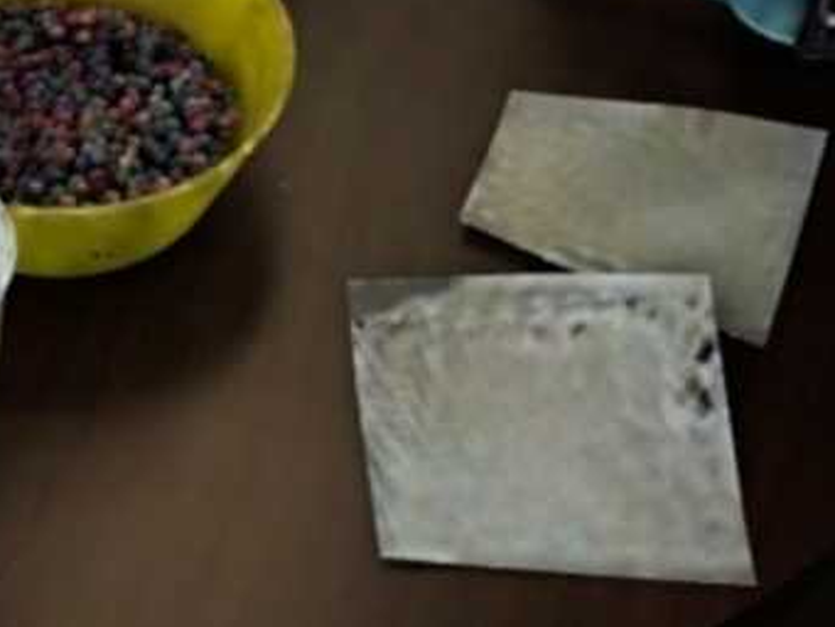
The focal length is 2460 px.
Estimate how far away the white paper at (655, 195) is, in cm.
92.4
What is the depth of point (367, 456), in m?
0.85
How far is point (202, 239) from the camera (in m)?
0.93
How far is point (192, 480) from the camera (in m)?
0.85
